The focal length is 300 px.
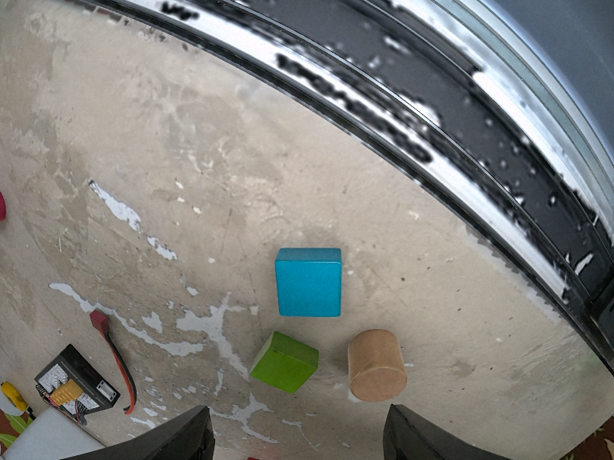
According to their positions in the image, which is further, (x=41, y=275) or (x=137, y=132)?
(x=41, y=275)

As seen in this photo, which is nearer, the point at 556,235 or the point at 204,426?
the point at 204,426

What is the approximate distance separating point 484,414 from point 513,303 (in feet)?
0.39

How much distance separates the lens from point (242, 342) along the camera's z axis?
16.3cm

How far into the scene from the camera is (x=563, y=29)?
0.08m

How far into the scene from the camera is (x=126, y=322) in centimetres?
16.9

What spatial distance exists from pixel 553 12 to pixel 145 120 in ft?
0.70

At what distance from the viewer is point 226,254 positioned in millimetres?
143

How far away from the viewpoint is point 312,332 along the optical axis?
0.513ft

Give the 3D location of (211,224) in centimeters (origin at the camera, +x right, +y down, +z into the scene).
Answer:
(-4.6, -0.3, 13.8)

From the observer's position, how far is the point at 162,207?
5.40 inches

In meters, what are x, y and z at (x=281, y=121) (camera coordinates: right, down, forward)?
(-0.011, -0.046, 0.119)

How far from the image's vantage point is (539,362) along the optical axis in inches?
6.24

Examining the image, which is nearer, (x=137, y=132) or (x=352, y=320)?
(x=137, y=132)

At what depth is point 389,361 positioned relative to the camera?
128 millimetres

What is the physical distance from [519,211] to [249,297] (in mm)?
148

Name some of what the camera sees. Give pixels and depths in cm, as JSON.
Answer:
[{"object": "black rectangular case", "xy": [64, 388], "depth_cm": 18.5}, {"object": "blue block", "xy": [312, 297], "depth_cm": 13.0}, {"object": "natural wood round block", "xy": [377, 366], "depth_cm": 12.5}, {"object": "green block", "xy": [289, 357], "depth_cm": 14.4}]

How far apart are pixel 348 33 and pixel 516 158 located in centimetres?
9.5
